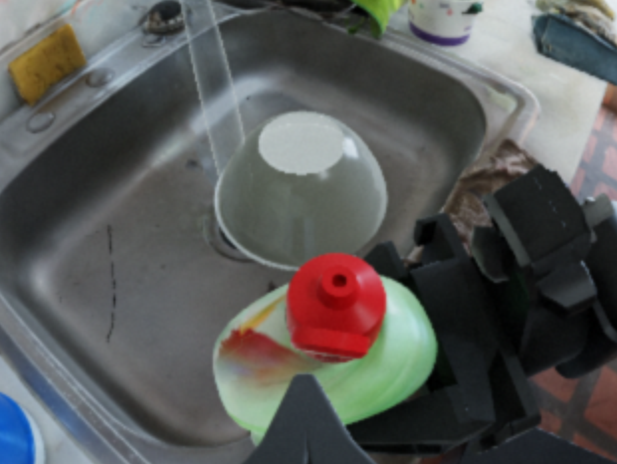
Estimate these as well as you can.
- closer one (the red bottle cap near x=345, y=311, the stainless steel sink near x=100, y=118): red bottle cap
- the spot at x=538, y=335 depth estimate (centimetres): 18.6
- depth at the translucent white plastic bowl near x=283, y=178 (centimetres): 54.1
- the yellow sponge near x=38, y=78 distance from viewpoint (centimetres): 55.9
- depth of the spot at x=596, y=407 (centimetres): 128.1
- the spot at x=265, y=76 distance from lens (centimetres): 77.0
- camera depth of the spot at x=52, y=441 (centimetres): 33.5
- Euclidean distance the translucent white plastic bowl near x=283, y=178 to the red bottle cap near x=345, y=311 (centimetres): 42.6
